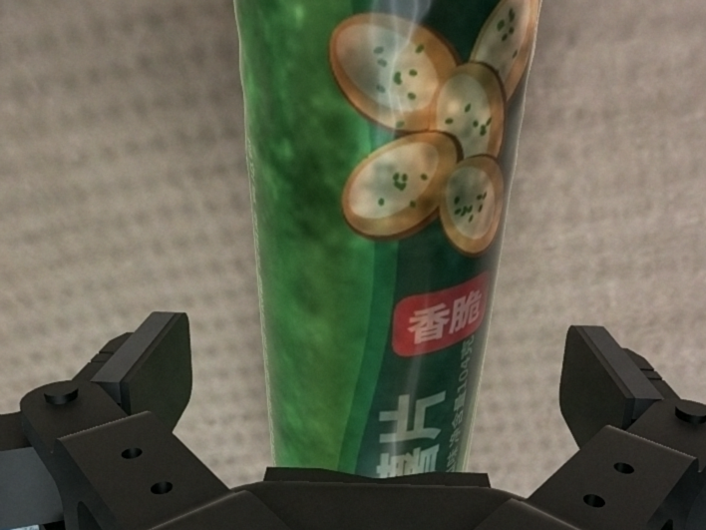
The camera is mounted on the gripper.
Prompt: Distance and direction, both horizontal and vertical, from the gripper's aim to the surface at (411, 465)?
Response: 0.4 in to the right; 1.7 in down.

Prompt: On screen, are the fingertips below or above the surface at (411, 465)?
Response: Above.

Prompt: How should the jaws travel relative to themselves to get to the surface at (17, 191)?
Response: 4.6 in to the left; 1.0 in up; 2.7 in forward.

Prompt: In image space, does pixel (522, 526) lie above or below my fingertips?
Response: Below.

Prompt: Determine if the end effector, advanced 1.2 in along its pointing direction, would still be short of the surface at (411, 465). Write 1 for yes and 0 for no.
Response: 0

